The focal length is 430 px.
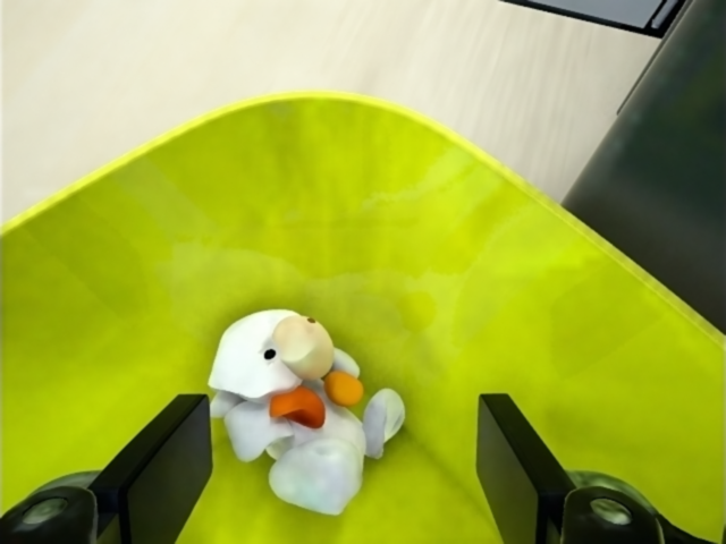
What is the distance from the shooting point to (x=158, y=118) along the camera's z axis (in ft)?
0.66

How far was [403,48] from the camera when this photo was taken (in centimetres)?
21.7

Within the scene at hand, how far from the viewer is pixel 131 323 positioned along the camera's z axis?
0.12 meters

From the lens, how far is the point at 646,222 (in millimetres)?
99

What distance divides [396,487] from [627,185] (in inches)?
4.32

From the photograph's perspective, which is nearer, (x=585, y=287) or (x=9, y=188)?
(x=585, y=287)

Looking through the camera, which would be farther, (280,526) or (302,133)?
(280,526)

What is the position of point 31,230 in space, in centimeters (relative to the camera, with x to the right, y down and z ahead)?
(-6.8, -0.8, 8.9)

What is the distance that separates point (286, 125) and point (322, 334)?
0.175ft

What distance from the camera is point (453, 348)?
0.421ft

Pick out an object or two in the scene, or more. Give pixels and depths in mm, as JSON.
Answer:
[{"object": "white plush bird", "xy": [254, 376], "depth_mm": 109}]

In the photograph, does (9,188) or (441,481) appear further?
(9,188)

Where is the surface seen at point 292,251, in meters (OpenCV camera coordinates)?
(-0.021, -0.006, 0.130)

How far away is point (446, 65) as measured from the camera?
0.21 meters

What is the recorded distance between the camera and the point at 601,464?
110mm

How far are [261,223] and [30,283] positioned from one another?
0.05 meters

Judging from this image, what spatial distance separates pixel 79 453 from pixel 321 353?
75 millimetres

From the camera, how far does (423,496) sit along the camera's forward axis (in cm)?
13.8
